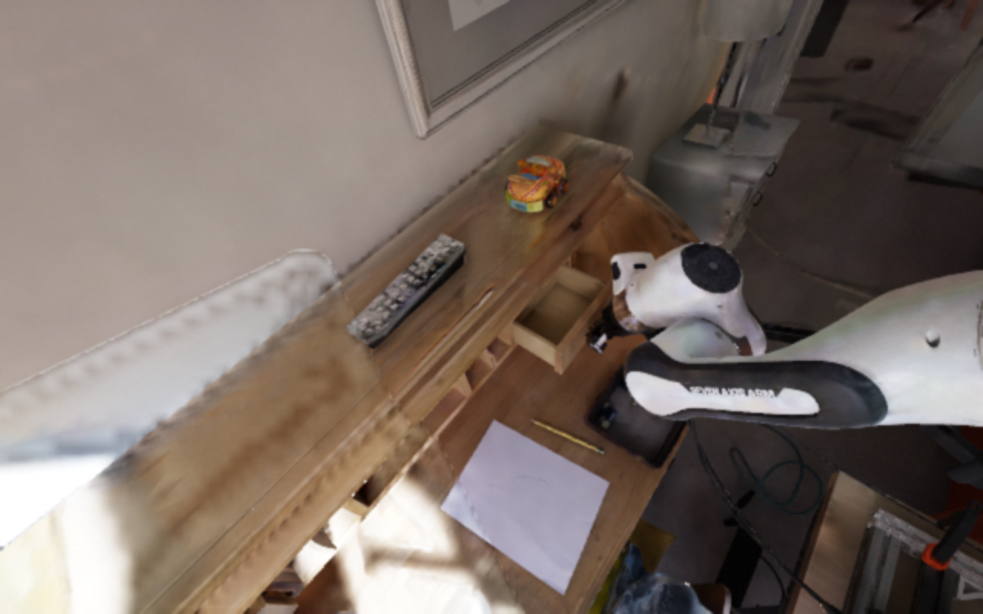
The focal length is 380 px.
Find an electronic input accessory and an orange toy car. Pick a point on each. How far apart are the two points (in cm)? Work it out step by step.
Electronic input accessory: pixel (441, 249), depth ~ 61.3 cm
Orange toy car: pixel (518, 194), depth ~ 65.4 cm
Gap across the image ~ 16.1 cm
Depth gap = 65.4 - 61.3 = 4.1 cm
Straight-line distance = sqrt(gap across the image**2 + depth gap**2) = sqrt(16.1**2 + 4.1**2) = 16.6 cm
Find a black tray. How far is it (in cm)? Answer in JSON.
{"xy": [641, 432], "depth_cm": 83.1}
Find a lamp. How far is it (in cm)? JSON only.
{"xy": [727, 17], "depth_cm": 120.1}
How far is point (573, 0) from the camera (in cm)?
81.5
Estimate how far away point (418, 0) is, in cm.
55.9
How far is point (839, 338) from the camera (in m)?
0.30
